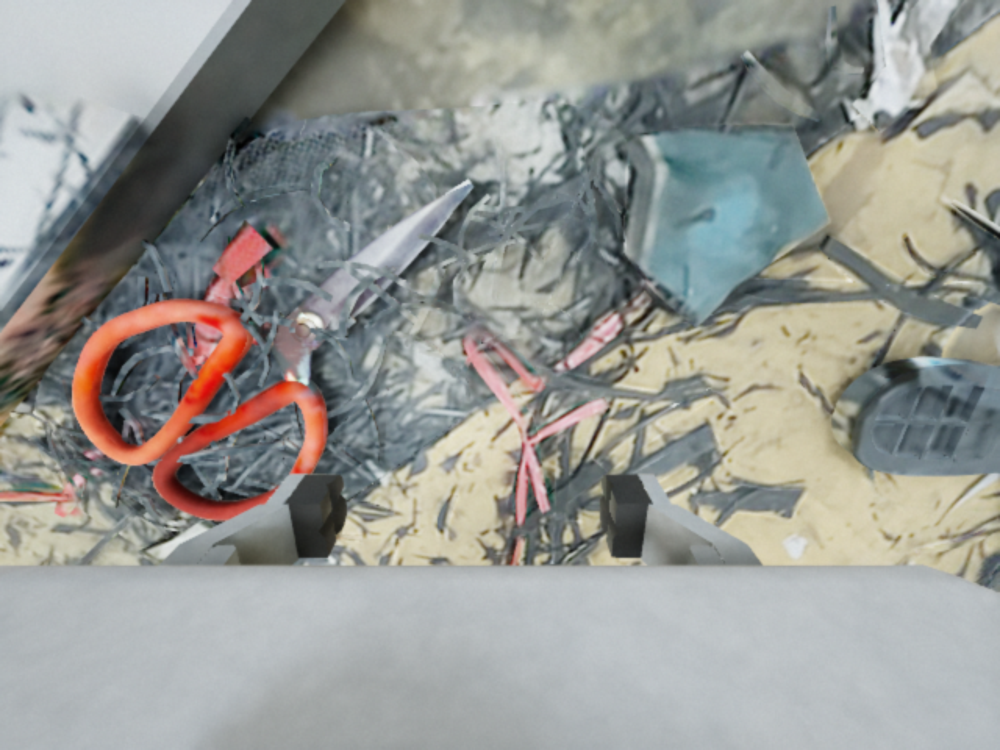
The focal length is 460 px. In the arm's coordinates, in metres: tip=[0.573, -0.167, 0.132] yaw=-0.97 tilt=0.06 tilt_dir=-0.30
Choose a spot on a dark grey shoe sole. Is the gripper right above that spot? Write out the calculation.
Dark grey shoe sole: at (957, 428)
Spot straight below the gripper: (474, 374)
Gap right in the picture ~ 0.276 m
Gap up in the picture ~ -0.033 m
Picture right, in the arm's axes = (cos(yaw), sin(yaw)) = (cos(-0.97), sin(-0.97)) = (0.565, -0.825)
Picture up, in the arm's axes = (-sin(yaw), cos(yaw)) = (0.825, 0.565)
Move = gap right * picture right + gap up * picture up = 0.276 * (0.565, -0.825) + (-0.033) * (0.825, 0.565) = (0.129, -0.246) m
New position = tip + move = (0.573, -0.167) + (0.129, -0.246) = (0.702, -0.413) m
Distance to move = sqrt(0.129**2 + (-0.246)**2) = 0.278 m
Lined up (within 0.02 m)? 0.278 >= 0.02, so no
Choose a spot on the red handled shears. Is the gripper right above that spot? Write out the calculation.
Red handled shears: at (161, 313)
Spot straight below the gripper: (474, 374)
Gap right in the picture ~ -0.145 m
Gap up in the picture ~ 0.039 m
Picture right, in the arm's axes = (cos(yaw), sin(yaw)) = (cos(-0.97), sin(-0.97)) = (0.565, -0.825)
Picture up, in the arm's axes = (-sin(yaw), cos(yaw)) = (0.825, 0.565)
Move = gap right * picture right + gap up * picture up = -0.145 * (0.565, -0.825) + 0.039 * (0.825, 0.565) = (-0.050, 0.142) m
New position = tip + move = (0.573, -0.167) + (-0.050, 0.142) = (0.523, -0.025) m
Distance to move = sqrt((-0.050)**2 + 0.142**2) = 0.151 m
Lined up (within 0.02 m)? 0.151 >= 0.02, so no
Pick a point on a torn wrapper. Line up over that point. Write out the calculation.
Torn wrapper: at (894, 80)
Spot straight below the gripper: (474, 374)
Gap right in the picture ~ 0.202 m
Gap up in the picture ~ 0.144 m
Picture right, in the arm's axes = (cos(yaw), sin(yaw)) = (cos(-0.97), sin(-0.97)) = (0.565, -0.825)
Picture up, in the arm's axes = (-sin(yaw), cos(yaw)) = (0.825, 0.565)
Move = gap right * picture right + gap up * picture up = 0.202 * (0.565, -0.825) + 0.144 * (0.825, 0.565) = (0.233, -0.085) m
New position = tip + move = (0.573, -0.167) + (0.233, -0.085) = (0.806, -0.252) m
Distance to move = sqrt(0.233**2 + (-0.085)**2) = 0.248 m
Lined up before moving (within 0.02 m)? 0.248 >= 0.02, so no
